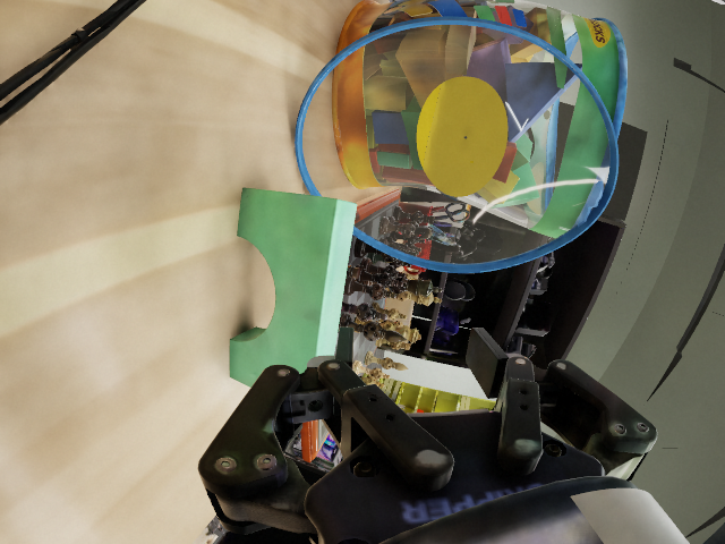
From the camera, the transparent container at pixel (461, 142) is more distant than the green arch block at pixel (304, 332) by 3.5 cm.
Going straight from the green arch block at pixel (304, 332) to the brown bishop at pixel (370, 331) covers 20.7 cm.
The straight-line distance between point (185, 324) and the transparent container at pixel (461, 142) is 24.8 cm.
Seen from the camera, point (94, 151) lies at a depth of 9.6 cm.
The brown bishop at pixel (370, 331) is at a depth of 40.1 cm.
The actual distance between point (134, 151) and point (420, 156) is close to 21.5 cm.
